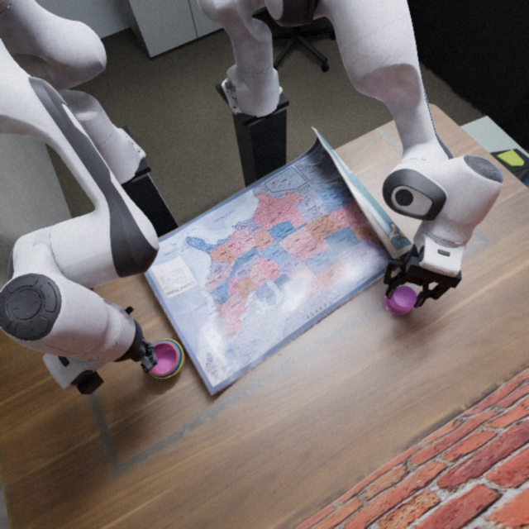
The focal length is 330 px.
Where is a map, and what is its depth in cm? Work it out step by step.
Location: (268, 260)
Edge pixels: (173, 328), (365, 188)
Size in the image = √((365 - 173)² + (328 - 188)²) = 238 px
Physical size ≈ 60.0 cm
Depth = focal length × physical size / size in the image = 330 × 60.0 / 238 = 83.2 cm
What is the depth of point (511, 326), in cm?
77.1
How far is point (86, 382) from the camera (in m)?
0.484
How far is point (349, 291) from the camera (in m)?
0.819
